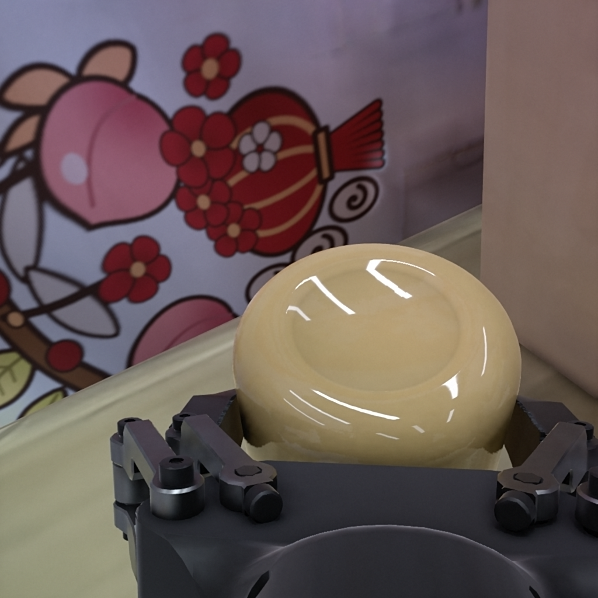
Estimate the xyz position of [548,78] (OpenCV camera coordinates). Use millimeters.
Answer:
(109, -96, 296)

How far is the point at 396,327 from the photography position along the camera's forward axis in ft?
0.629

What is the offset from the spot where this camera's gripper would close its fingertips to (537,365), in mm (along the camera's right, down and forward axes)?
(113, 6, 155)

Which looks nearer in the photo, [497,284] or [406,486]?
[406,486]

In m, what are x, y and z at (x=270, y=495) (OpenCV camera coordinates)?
(-0.005, 0.035, 0.121)

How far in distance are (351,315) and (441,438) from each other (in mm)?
45

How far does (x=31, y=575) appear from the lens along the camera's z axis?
1.125 feet

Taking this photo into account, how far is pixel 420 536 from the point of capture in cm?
9.3

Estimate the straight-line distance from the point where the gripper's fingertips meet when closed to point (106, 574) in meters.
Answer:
0.187

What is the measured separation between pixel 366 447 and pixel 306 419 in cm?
1.7

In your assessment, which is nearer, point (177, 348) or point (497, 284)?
point (497, 284)

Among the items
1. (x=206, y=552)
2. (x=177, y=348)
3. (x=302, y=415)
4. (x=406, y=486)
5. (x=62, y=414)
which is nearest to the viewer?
(x=206, y=552)

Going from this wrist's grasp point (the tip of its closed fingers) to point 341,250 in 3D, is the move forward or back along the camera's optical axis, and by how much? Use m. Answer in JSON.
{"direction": "back", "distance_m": 0.024}

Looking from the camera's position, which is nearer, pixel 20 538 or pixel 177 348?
pixel 20 538

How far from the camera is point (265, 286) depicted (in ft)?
0.683

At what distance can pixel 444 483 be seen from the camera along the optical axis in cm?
13.8

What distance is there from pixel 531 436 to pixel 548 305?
0.206 meters

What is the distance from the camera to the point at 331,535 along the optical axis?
97 mm

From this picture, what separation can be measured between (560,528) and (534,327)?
28.3cm

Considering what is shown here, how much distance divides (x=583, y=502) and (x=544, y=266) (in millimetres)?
256

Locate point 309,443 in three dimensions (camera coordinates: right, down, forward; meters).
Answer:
(0.003, 0.037, 0.172)

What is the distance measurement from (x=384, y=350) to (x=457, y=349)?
2.0 centimetres

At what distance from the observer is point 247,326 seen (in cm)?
19.6

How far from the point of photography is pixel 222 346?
446 mm

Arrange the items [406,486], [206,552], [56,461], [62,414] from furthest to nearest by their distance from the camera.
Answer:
1. [62,414]
2. [56,461]
3. [406,486]
4. [206,552]

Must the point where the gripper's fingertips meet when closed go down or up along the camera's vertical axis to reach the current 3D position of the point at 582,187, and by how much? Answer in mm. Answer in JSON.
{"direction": "up", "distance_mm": 83}

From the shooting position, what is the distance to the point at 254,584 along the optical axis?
101mm
